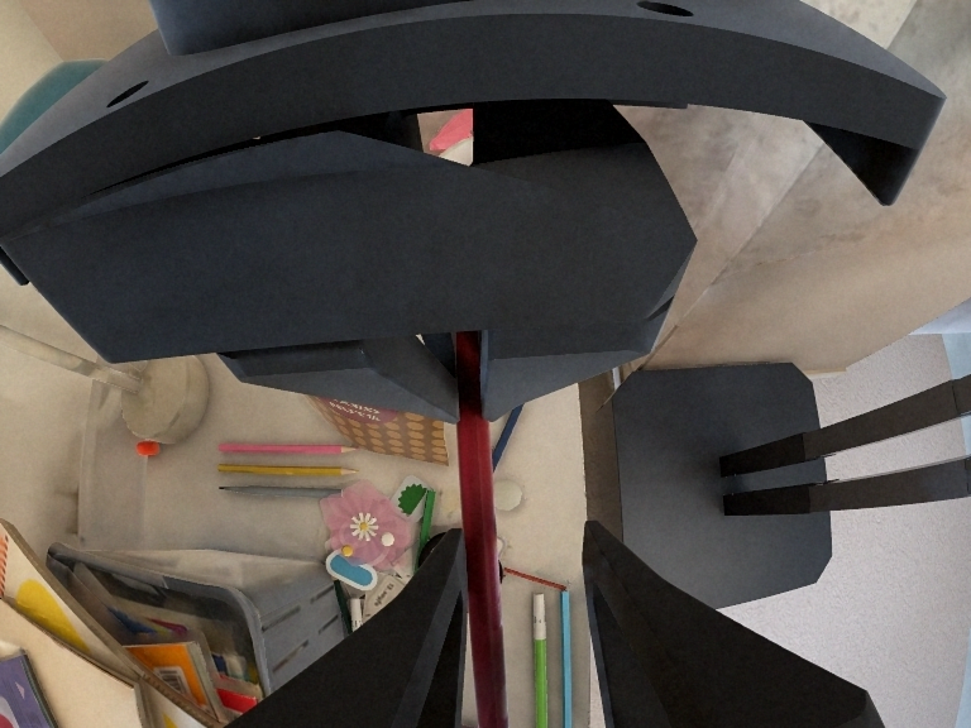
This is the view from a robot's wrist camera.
The fingertips would come level with the pink pencil located at (249, 449) after a forward move of 24.7cm.
In this image, the pink flower clip located at (372, 518) sits on the gripper's left.
To line the gripper up with the pink pencil located at (249, 449), it needs to move 23.5cm to the left.
The lateral and vertical move bringing the gripper in line with point (350, 573) is 12.6cm to the left and 21.7cm down.
Relative to the end effector, the yellow pencil located at (286, 469) falls on the left.
